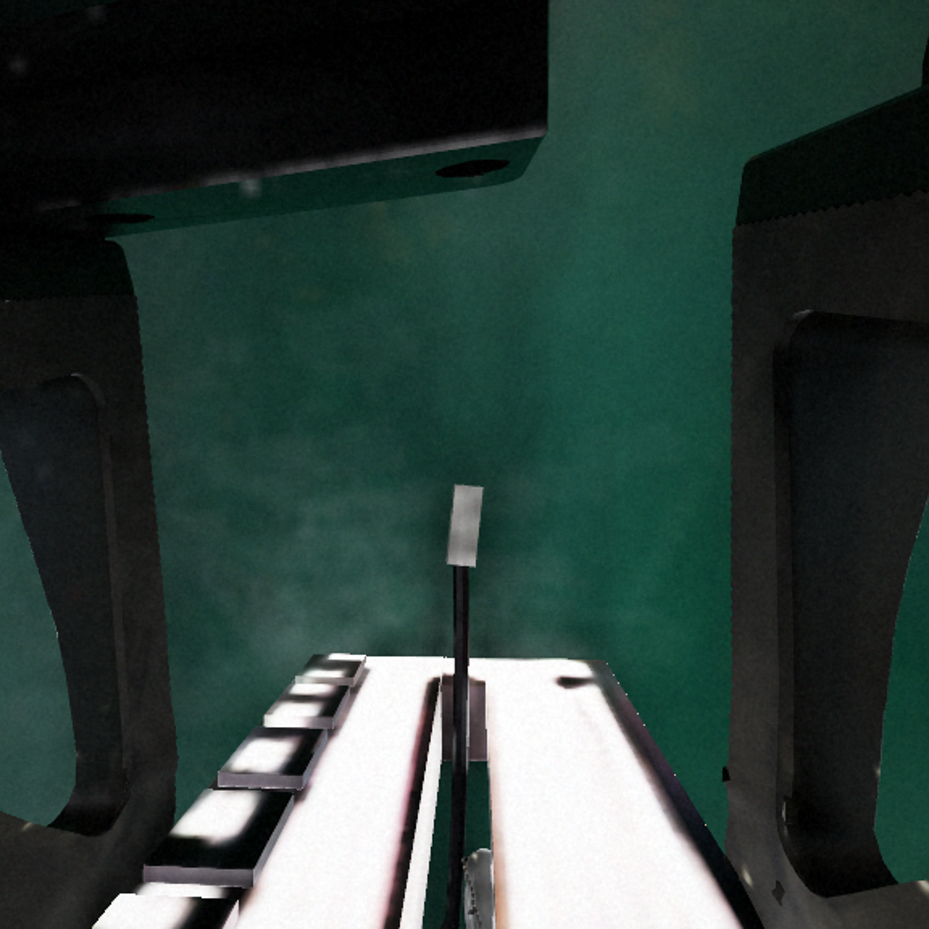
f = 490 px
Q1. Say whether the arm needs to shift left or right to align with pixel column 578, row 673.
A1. right

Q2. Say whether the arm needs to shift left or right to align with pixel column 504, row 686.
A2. right

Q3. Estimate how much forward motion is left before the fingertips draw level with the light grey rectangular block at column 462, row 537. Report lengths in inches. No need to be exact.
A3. 1 in

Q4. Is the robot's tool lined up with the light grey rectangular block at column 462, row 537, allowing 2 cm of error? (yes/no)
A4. no

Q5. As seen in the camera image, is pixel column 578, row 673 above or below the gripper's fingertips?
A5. above

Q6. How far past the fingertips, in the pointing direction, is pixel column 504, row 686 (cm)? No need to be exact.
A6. 2 cm

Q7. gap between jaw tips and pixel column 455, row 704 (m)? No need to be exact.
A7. 0.03 m

